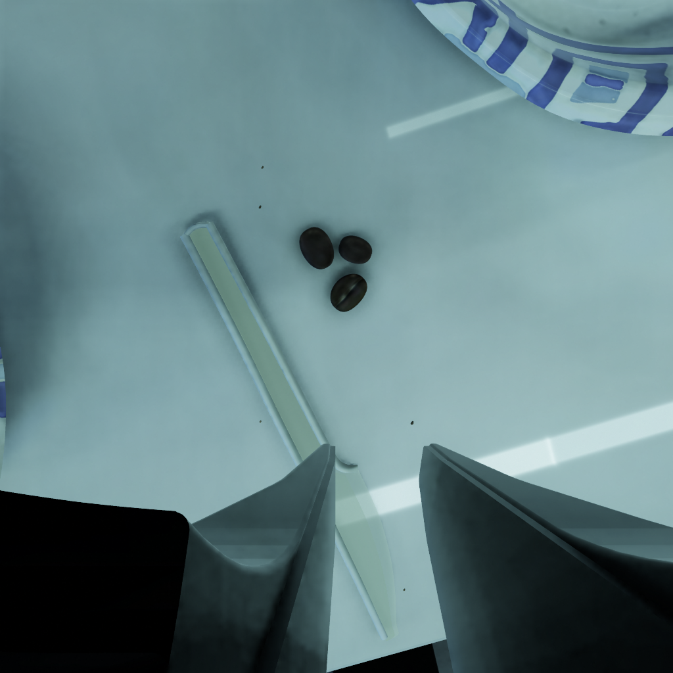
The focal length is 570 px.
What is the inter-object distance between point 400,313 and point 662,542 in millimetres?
125

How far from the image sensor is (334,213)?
162 mm

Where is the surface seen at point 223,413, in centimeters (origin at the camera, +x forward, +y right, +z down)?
(17.6, -3.5, 2.4)

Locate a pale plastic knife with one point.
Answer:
(236,298)

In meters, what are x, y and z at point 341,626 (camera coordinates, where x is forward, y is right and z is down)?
(0.194, 0.002, 0.099)

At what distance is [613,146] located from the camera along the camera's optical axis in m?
0.159

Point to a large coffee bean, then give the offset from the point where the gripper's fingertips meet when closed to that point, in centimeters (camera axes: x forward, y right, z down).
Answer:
(318,257), offset (4.5, -1.4, -4.7)

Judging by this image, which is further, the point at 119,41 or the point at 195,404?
the point at 195,404

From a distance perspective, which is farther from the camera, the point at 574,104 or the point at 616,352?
the point at 616,352

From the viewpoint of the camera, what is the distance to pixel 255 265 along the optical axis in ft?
0.543

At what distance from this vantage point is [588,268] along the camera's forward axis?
6.56 inches

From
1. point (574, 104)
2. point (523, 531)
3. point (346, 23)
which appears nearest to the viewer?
point (523, 531)

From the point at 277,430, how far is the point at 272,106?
3.73 inches

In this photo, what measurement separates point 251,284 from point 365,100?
0.060 meters

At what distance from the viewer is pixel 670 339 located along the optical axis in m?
0.172

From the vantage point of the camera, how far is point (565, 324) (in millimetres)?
170

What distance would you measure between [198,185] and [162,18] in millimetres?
43

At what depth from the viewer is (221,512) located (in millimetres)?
58

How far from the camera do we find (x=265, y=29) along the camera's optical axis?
0.496ft
